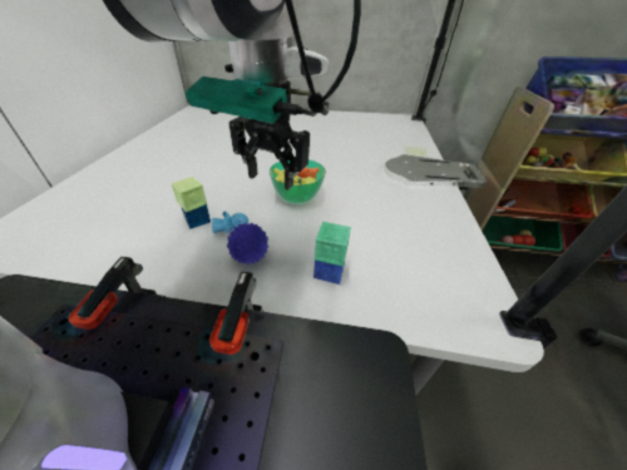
1. Is it the case that the purple ball at pixel (256, 241) lies farther from the camera than the spot at pixel (455, 24)? (yes/no)
no
2. What's nearer the camera in this picture, the green block at pixel (339, 233) or the grey metal plate at pixel (430, 172)?
the green block
3. What's the z-distance of the yellow-green block at pixel (187, 197) from the camera?
584 millimetres
4. 1000 millimetres — is the blue block at pixel (320, 270) closer than that to the camera? (yes/no)
yes
